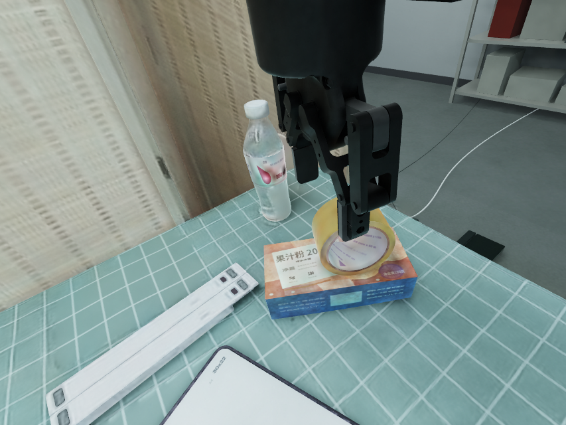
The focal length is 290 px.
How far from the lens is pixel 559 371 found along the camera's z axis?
0.995ft

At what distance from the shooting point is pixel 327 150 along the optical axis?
178 millimetres

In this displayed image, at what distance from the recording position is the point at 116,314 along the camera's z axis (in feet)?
1.44

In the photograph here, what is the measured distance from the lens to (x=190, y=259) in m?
0.51

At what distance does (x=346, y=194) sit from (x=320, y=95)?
0.201 ft

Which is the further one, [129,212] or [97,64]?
[129,212]

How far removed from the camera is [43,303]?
47.2 cm

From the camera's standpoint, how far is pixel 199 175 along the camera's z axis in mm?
585

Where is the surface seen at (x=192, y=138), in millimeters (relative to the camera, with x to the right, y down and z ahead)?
(-166, -137, 542)

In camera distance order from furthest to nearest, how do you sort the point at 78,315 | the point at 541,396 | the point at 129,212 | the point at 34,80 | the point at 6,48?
the point at 129,212, the point at 78,315, the point at 34,80, the point at 6,48, the point at 541,396

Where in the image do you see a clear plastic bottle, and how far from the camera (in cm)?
(273, 201), 51.8 cm

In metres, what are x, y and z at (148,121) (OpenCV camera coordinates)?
(-0.219, -0.149, 0.484)

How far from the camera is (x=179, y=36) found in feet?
1.49

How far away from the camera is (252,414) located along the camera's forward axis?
308 millimetres

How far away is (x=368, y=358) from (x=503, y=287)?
0.22 m

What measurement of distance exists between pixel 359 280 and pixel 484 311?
16.7 centimetres

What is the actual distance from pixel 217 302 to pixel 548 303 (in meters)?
0.44

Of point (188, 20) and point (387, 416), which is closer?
point (387, 416)

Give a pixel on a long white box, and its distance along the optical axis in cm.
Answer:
[141, 364], 35.6 cm
